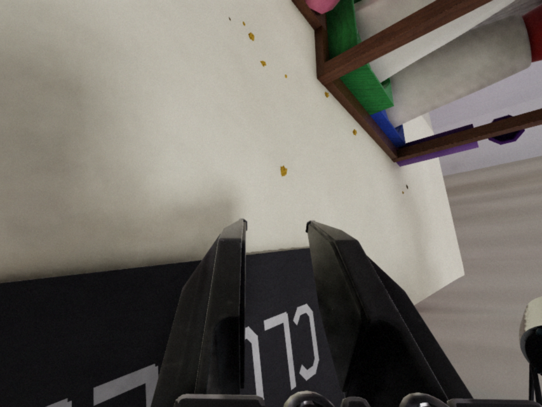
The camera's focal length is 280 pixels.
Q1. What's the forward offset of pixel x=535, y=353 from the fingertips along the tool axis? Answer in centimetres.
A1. To be level with pixel x=535, y=353, the gripper must still advance 8.4 centimetres.

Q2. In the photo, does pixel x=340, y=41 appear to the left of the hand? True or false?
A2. False.

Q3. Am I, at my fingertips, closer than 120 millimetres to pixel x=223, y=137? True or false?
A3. True.

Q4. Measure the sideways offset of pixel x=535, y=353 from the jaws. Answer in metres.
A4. The horizontal offset in the image from the tool tip to pixel x=535, y=353 is 0.267 metres right.

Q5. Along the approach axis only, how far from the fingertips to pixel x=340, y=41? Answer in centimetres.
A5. Along the gripper's pointing direction, pixel x=340, y=41 lies ahead of the fingertips by 21.1 centimetres.

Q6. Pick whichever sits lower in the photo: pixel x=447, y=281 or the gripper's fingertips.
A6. In the photo, pixel x=447, y=281 appears lower than the gripper's fingertips.

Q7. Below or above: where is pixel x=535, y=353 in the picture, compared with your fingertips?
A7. Pixel x=535, y=353 appears below the fingertips in the picture.

